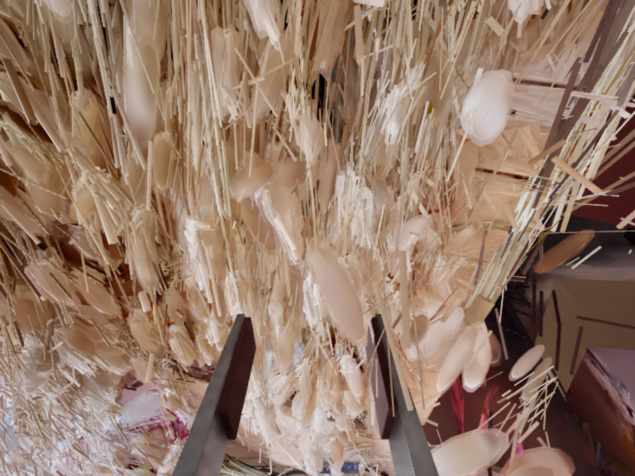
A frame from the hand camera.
Checking: how far is pixel column 578, row 390 from my camera right now? Answer in centimetres.
43.5 centimeters.

ok so pixel column 589, row 120 and pixel column 163, row 364, which one is further away from the camera in this shot
Pixel column 163, row 364.

Looking at this photo, what's the depth of pixel column 376, row 99? Answer in centimetres.
13.3 centimeters.

Relative to the camera, is pixel column 132, row 402 nearer than pixel column 495, row 473?
No.

Estimate depth: pixel column 241, row 436. Answer in centimetres.
39.0 centimeters.

Taking depth into account, what's the distance between pixel column 241, row 436 and pixel column 132, row 402? Answer in centimetres.
15.3 centimeters.

how far away is pixel column 376, row 99 from pixel column 163, row 364
Answer in centimetres.
37.4 centimeters.

